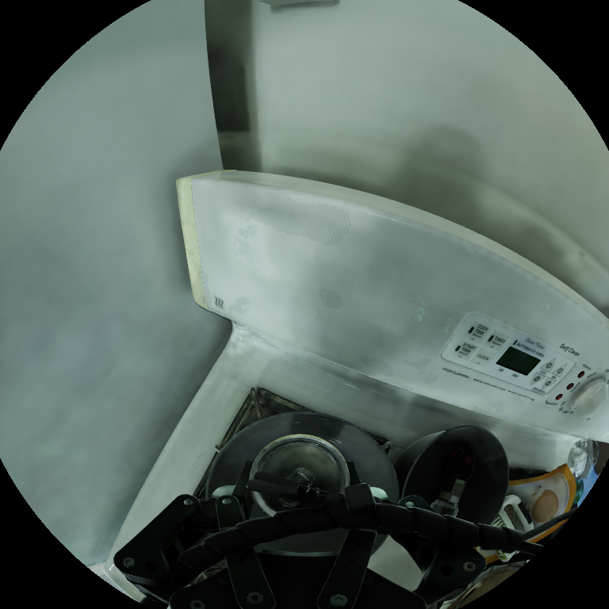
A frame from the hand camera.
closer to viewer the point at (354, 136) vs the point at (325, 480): point at (325, 480)
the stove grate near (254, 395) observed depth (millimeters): 289
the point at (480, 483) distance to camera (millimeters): 205
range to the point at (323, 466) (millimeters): 105
